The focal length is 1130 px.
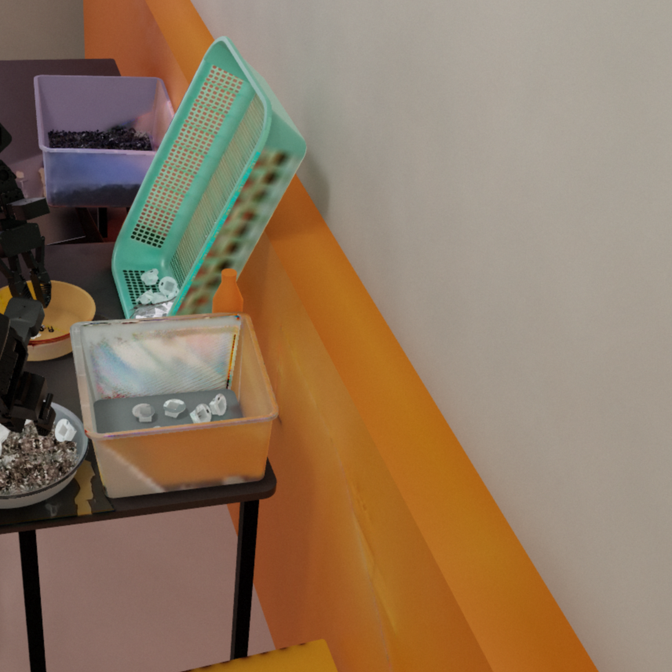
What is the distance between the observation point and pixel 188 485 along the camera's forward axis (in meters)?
1.759

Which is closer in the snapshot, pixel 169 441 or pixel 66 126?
pixel 169 441

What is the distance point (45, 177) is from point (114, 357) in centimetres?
70.0

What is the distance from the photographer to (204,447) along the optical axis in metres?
1.713

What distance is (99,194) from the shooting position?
2458mm

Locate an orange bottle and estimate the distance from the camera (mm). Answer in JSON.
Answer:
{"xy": [229, 291], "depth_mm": 1915}

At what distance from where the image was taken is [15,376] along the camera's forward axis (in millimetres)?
1593

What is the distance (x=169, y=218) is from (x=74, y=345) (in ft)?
1.676

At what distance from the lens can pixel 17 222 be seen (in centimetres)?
201.1

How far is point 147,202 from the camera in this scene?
7.305ft

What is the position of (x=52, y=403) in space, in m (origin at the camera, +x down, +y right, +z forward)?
(0.110, -0.458, 1.840)

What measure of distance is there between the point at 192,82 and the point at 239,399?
2.040ft

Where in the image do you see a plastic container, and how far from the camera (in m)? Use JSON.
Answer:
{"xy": [133, 458], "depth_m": 1.687}

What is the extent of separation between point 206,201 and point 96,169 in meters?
0.366

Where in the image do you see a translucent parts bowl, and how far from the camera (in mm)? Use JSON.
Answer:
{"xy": [52, 487], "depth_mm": 1689}

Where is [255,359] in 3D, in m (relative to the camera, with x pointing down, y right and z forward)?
(0.039, -0.131, 1.839)

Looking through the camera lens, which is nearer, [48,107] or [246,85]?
[246,85]

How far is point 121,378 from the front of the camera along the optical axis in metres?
1.916

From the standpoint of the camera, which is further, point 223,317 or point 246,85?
point 246,85

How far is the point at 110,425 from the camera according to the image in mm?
1870
